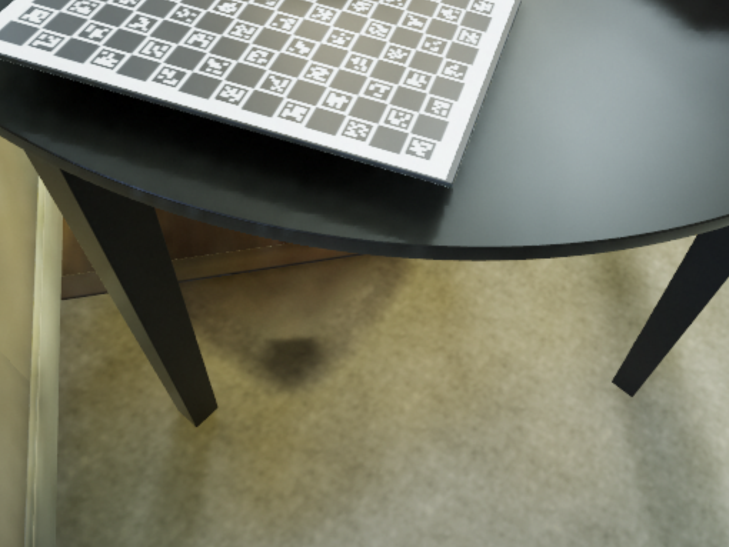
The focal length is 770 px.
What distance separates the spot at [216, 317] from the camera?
Approximately 1.28m.
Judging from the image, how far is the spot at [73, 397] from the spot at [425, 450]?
I'd say 0.52m.
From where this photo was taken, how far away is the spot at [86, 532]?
1.12m, roughly.
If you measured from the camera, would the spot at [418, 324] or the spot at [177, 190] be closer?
That would be the spot at [177, 190].
